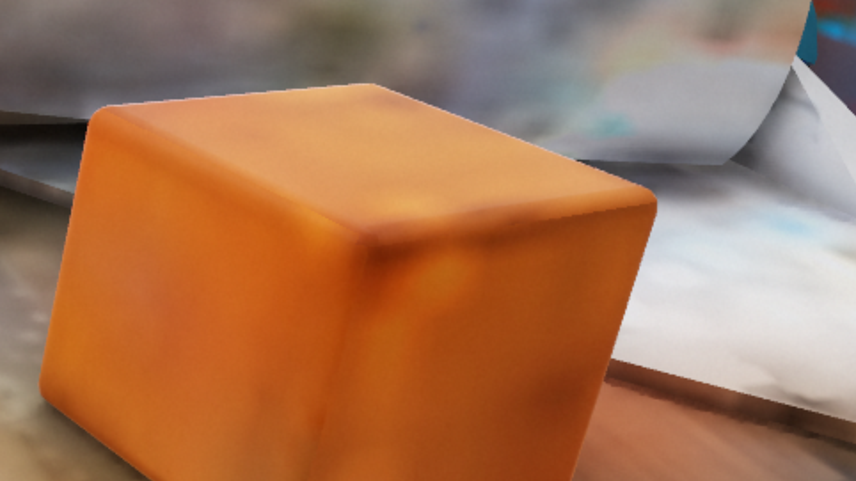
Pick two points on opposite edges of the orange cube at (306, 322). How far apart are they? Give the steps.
Real size ≈ 8.6 cm
Endpoints: (64, 245), (592, 413)
Size in the image = √((592 - 64)² + (413 - 245)²) = 554 px
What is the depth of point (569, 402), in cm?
20.0
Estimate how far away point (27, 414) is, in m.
0.22
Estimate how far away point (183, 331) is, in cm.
19.3
